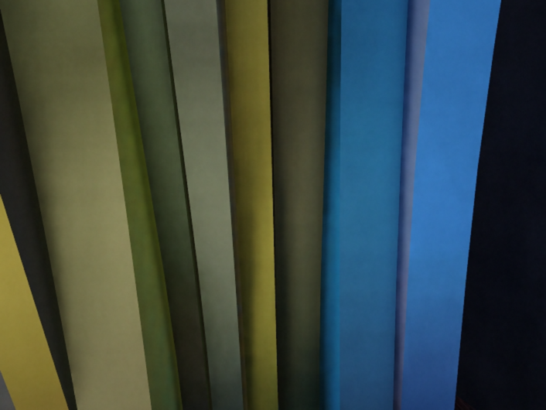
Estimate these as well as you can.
Along the tool axis, the spot at x=497, y=350 sits beyond the tool tip by 0.4 inches.
Centering the tool tip on the spot at x=497, y=350 calls for a sideways translation of 1.8 inches to the right.
